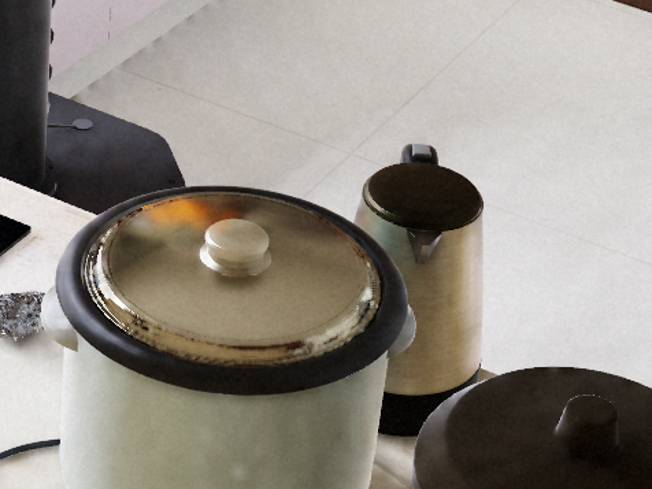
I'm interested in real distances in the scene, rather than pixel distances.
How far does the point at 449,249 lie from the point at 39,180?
116.4cm

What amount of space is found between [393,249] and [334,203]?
6.166 ft

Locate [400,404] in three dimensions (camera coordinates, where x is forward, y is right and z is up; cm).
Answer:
(231.6, 7.1, -15.2)

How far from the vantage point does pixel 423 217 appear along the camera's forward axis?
7.348 feet

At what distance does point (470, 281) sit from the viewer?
228.3 cm

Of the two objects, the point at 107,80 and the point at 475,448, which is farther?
the point at 107,80

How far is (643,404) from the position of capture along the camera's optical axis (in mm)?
1981

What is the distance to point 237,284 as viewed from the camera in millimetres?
2065

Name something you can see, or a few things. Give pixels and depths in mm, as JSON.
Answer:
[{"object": "rice cooker lid", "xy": [262, 251], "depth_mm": 2076}]

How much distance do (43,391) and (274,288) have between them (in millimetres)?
372

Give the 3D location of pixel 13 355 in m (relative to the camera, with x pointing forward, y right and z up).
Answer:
(2.384, -0.306, -0.108)

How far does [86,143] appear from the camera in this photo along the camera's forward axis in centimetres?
343.4

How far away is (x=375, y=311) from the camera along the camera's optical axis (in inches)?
82.25

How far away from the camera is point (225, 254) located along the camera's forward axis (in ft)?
6.778

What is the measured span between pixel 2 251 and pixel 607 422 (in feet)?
2.759

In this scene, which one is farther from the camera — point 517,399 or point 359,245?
point 359,245

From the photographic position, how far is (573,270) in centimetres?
402.9

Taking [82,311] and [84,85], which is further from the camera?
[84,85]
